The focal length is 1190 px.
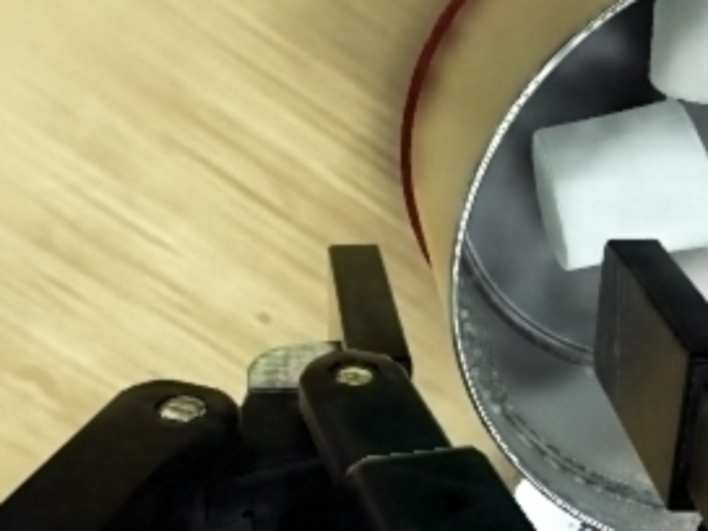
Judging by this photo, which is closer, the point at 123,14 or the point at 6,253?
the point at 123,14

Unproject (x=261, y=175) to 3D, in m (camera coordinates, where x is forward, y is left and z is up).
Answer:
(0.282, 0.022, 0.021)

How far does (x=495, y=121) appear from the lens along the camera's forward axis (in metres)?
0.193

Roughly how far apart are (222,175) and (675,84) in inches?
4.15

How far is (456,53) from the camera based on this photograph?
238mm

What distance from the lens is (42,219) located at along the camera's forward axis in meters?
0.283

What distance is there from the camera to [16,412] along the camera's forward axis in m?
0.303

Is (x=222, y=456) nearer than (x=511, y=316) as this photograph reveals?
Yes

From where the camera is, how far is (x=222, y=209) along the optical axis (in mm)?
285

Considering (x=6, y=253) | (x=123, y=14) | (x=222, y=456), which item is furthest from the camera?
(x=6, y=253)

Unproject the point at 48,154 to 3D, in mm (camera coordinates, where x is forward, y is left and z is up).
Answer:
(277, 72, 26)

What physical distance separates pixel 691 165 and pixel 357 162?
0.080m

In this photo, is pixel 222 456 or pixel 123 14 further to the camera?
pixel 123 14

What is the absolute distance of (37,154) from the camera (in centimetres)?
27.7

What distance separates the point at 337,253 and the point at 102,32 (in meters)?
0.127

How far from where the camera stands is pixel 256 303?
29.5 centimetres

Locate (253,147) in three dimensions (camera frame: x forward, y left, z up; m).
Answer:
(0.279, 0.024, 0.028)

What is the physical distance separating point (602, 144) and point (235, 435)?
13.8 centimetres

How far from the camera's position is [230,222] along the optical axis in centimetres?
28.6

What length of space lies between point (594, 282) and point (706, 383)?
0.434 ft

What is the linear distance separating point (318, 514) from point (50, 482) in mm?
31

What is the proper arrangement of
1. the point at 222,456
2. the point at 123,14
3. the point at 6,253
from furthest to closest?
1. the point at 6,253
2. the point at 123,14
3. the point at 222,456

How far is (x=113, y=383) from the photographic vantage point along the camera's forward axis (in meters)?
0.301
